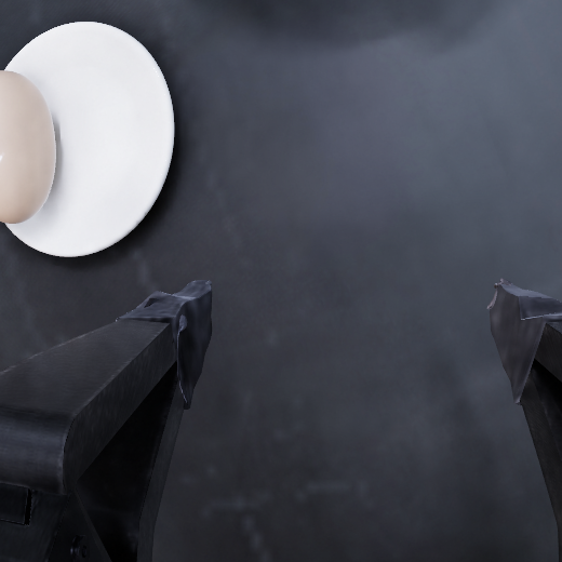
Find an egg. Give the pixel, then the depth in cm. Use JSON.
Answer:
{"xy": [19, 155], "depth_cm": 21.4}

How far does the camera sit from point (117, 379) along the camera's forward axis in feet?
0.307

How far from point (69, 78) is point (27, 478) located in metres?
0.208

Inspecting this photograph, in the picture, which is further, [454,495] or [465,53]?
[454,495]

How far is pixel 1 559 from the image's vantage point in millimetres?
67

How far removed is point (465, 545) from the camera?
0.224 m

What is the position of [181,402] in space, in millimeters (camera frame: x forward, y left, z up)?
(131, 22, -27)

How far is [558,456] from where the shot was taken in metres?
0.109

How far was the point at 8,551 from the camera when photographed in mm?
68

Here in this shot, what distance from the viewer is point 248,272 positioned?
0.234m

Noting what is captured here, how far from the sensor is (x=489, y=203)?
0.678 feet

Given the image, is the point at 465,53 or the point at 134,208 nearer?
the point at 465,53

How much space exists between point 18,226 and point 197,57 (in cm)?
10.5

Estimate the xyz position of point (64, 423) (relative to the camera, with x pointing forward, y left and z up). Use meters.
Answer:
(0.078, 0.029, -0.019)

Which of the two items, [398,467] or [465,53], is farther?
[398,467]

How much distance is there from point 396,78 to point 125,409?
0.529 ft

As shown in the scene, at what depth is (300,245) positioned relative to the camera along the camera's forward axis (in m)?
0.227

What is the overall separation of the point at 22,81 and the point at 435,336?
188 mm
